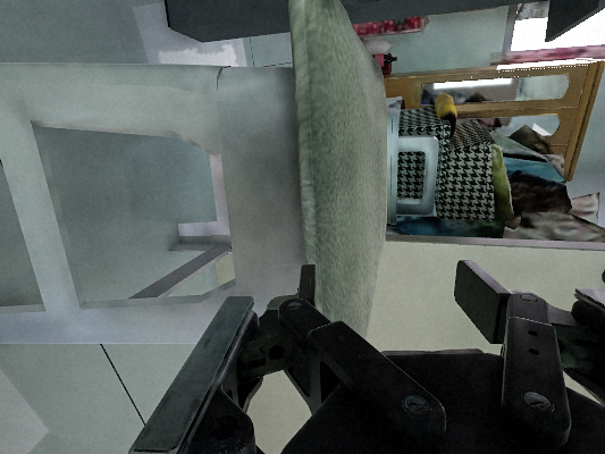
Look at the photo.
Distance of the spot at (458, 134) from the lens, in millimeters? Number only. 1144
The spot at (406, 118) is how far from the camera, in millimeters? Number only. 1147
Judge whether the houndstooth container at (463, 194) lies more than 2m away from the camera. No.
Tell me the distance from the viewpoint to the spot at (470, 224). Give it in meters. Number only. 1.115
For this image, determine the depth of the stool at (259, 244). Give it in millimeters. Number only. 297
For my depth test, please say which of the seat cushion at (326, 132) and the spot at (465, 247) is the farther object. spot at (465, 247)
